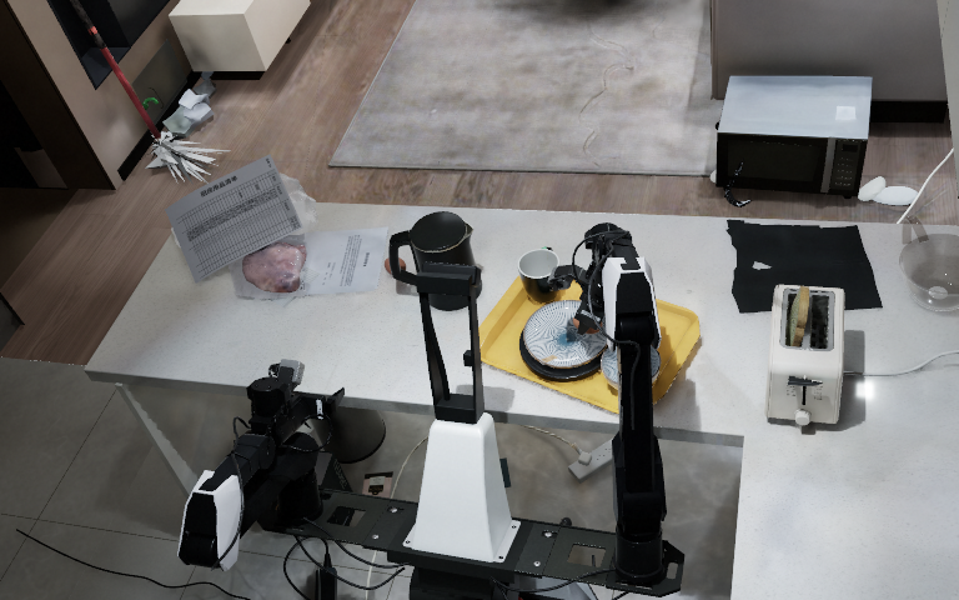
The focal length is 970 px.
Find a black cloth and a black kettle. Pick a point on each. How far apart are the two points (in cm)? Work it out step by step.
Black cloth: pixel (779, 248), depth ≈ 211.5 cm
Black kettle: pixel (440, 239), depth ≈ 204.5 cm
Gap in the image plane ≈ 73.4 cm
Depth gap = 211.5 − 204.5 = 7.0 cm
Total distance = √(gap in the image plane² + depth gap²) = √(73.4² + 7.0²) = 73.7 cm
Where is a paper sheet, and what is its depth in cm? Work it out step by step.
Location: (236, 210)
Edges: (180, 244), (287, 191)
Span in pixels = √((287 − 180)² + (244 − 191)²) = 119 px
Physical span ≈ 29.6 cm
Depth = focal length × physical span ÷ span in pixels = 970 × 29.6 ÷ 119 = 241.3 cm
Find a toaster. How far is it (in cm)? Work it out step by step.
Location: (812, 381)
Edges: (801, 424), (811, 286)
Span in pixels = √((811 − 801)² + (424 − 286)²) = 138 px
Physical span ≈ 25.8 cm
Depth = focal length × physical span ÷ span in pixels = 970 × 25.8 ÷ 138 = 181.3 cm
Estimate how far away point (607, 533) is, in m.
1.818
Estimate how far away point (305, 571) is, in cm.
273.8
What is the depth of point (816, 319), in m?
1.849
